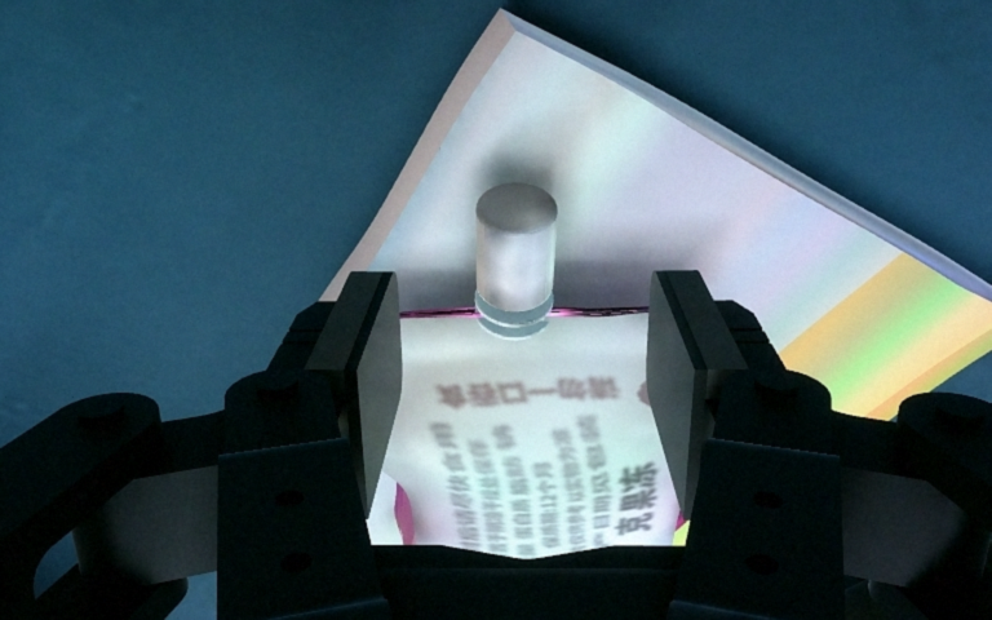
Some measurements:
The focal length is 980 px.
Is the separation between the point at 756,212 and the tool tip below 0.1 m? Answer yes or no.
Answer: yes
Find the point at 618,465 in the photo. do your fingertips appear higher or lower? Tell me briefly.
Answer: The fingertips are higher in the photo.
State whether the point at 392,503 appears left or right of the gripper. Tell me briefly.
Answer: My answer: left.
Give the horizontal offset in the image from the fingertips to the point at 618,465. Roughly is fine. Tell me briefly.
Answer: For the point at 618,465: 0.02 m to the right.
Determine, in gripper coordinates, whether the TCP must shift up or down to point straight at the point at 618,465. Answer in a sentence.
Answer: To aim directly at the point at 618,465, the end effector must shift, in its own frame, down.
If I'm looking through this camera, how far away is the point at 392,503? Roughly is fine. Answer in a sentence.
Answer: It's roughly 0.29 m from the lens.
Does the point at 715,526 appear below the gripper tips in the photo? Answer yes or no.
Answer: Yes.
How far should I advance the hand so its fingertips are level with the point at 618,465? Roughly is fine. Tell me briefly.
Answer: About 0.06 m, forward only.
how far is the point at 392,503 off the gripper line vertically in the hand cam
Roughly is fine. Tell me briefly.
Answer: 0.10 m down relative to the gripper axis.
